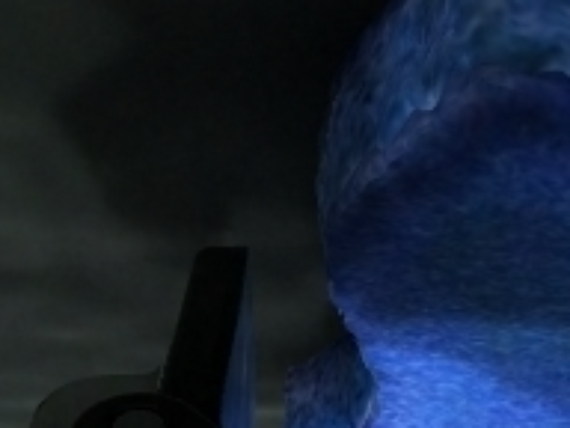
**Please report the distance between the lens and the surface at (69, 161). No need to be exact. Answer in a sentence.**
In camera coordinates, the surface at (69, 161) has a depth of 15 cm.

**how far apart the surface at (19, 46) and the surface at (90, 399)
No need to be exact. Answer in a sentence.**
A straight line from the surface at (19, 46) to the surface at (90, 399) would be 4 cm long.

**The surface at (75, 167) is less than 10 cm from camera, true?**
no

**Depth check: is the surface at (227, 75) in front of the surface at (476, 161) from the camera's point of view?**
no

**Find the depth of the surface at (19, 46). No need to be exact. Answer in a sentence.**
The image puts the surface at (19, 46) at a depth of 14 cm.

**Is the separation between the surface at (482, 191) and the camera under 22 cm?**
yes

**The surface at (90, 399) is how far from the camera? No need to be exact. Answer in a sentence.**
The range from the camera to the surface at (90, 399) is 13 cm.

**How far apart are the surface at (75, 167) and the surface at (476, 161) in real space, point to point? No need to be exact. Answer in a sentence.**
The vector from the surface at (75, 167) to the surface at (476, 161) has a length of 6 cm.

